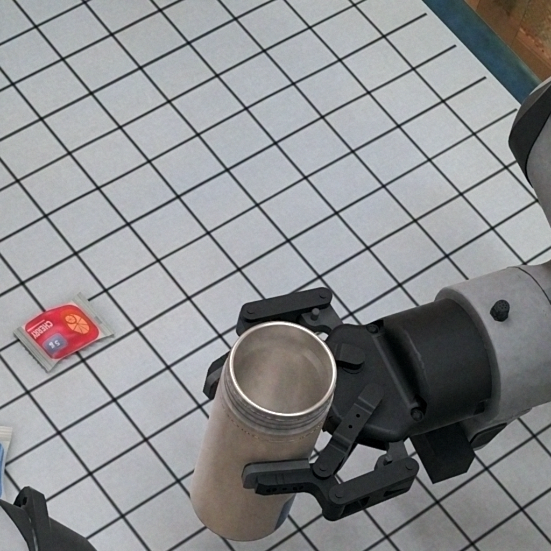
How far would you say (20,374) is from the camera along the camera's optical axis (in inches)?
52.85

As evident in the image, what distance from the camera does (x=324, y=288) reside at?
118.1 cm

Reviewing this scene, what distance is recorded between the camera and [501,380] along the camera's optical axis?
3.766 feet

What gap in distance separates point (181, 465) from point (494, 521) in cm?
22.2

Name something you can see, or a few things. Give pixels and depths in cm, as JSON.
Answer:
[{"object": "red candy packet", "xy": [43, 340], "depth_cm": 135.2}]

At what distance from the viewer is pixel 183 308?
1391 millimetres

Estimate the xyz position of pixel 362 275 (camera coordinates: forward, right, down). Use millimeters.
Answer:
(1429, 65, 0)

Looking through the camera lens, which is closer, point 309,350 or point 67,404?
point 309,350

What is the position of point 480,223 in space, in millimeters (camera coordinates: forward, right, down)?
(1471, 158, -40)

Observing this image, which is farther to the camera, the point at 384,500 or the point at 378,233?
the point at 378,233

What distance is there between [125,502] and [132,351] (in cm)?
11.9

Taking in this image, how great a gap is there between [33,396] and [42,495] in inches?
24.94

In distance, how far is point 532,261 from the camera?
1.46m

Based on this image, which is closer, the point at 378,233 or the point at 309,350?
the point at 309,350

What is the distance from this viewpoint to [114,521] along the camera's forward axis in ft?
4.24

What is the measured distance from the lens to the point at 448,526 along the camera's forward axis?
1328mm

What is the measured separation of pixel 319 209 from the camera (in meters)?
1.46

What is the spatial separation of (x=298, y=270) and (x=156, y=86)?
0.643 feet
